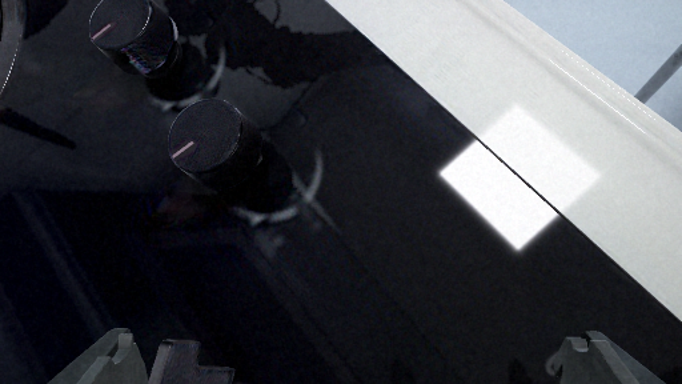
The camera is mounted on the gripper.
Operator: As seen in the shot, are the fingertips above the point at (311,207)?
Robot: No.
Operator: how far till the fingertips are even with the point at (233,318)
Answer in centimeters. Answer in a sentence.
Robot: Ignoring sideways offset, the point at (233,318) is ahead of the fingertips along the tool axis by 11.1 cm.
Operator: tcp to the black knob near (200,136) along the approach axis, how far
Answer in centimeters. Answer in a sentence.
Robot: Moving straight along its axis, the tool tip reaches the level of the black knob near (200,136) after 15.6 cm.
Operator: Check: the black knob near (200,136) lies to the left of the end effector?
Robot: yes
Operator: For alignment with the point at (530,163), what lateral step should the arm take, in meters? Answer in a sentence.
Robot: To be in line with the point at (530,163), the fingertips should slide 0.087 m right.
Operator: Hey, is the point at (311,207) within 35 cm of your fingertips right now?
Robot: yes
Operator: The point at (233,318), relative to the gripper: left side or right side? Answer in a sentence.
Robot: To reach the point at (233,318), the hand has to go left.
